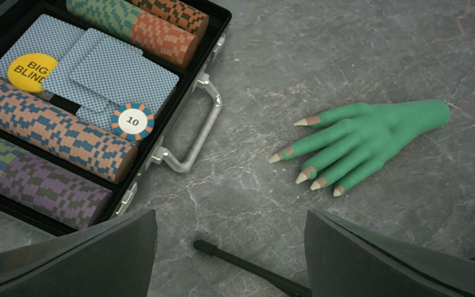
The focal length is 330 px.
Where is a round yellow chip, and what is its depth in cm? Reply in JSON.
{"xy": [31, 65], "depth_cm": 32.5}
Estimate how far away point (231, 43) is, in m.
0.426
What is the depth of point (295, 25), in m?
0.468
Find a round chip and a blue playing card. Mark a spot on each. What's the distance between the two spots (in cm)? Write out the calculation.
Round chip: at (126, 117), depth ≈ 31.7 cm
Blue playing card: at (135, 72), depth ≈ 34.2 cm
Gap across the image ≈ 4.8 cm
Depth gap = 34.2 − 31.7 = 2.5 cm
Total distance = √(gap across the image² + depth gap²) = √(4.8² + 2.5²) = 5.4 cm
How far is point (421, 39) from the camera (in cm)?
51.8
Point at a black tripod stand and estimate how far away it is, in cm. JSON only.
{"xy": [290, 285], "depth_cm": 26.3}
